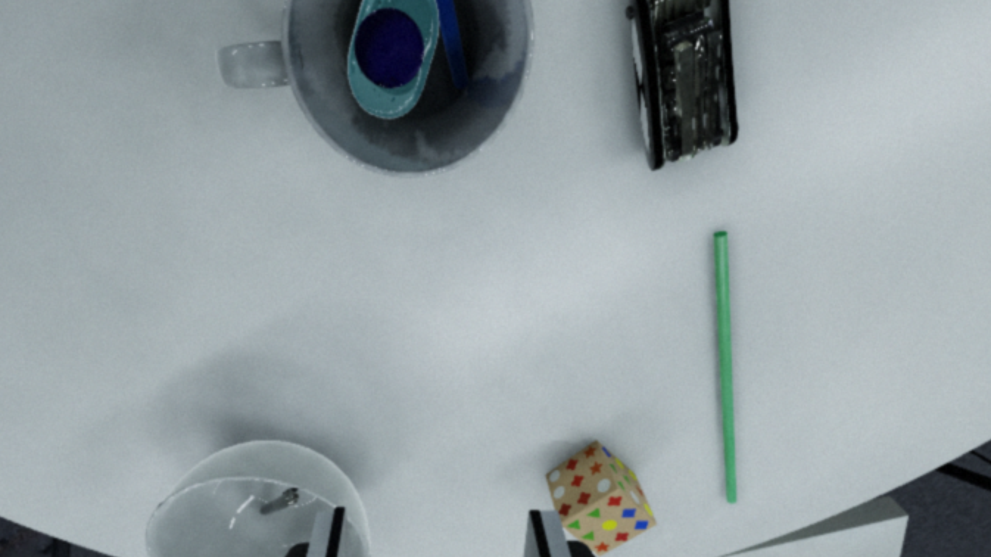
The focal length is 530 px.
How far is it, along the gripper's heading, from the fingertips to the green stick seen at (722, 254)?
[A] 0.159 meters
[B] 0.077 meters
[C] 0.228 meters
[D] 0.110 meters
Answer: C
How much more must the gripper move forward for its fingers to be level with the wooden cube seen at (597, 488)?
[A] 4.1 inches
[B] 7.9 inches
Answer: B
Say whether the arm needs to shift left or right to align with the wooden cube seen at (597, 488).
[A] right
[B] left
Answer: A
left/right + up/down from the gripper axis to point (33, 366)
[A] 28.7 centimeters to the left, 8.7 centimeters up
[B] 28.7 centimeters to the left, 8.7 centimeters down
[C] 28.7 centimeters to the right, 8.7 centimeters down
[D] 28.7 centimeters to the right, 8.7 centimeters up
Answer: B
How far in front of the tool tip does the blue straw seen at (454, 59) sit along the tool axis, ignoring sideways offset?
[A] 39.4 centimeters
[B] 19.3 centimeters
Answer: B
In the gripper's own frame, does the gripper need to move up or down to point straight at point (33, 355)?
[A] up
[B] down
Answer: B
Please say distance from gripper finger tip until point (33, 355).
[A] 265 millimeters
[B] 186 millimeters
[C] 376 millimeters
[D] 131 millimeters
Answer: C
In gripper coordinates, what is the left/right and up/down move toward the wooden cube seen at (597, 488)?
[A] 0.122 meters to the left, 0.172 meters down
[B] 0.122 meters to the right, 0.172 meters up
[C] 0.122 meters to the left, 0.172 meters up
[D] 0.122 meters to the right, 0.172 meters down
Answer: D
